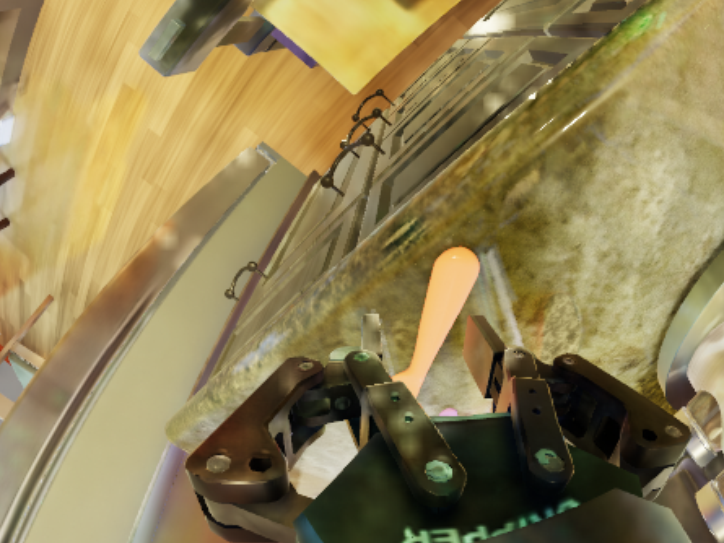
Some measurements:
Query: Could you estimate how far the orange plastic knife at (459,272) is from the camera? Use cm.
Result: approximately 18.2 cm
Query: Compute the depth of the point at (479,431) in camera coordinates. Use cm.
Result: approximately 9.0 cm
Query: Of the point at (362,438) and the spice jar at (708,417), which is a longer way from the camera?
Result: the spice jar at (708,417)
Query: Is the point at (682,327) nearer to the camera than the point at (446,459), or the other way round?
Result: the point at (446,459)
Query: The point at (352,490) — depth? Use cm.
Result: approximately 7.1 cm
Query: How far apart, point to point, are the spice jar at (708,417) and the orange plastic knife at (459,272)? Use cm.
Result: approximately 18.9 cm
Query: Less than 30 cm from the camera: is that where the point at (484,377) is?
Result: yes
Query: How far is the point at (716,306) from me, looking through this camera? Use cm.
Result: approximately 15.4 cm
